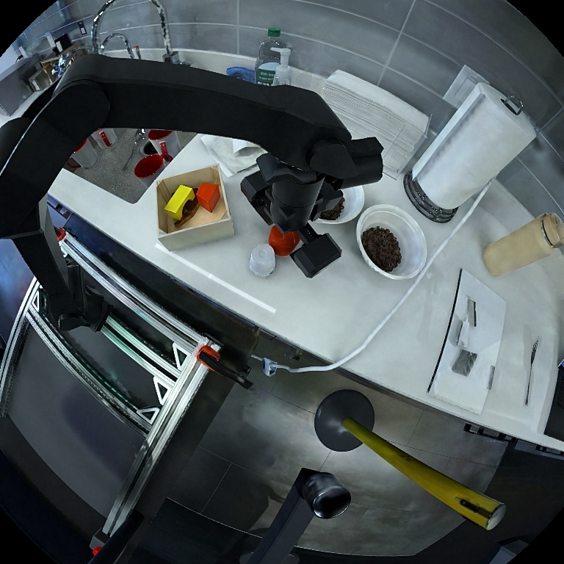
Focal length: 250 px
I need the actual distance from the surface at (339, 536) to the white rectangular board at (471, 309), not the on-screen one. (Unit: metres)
1.624 m
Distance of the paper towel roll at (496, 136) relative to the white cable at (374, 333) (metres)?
0.412 m
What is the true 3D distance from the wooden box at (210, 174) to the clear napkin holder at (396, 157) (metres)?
0.407 m
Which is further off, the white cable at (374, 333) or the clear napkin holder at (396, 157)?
the clear napkin holder
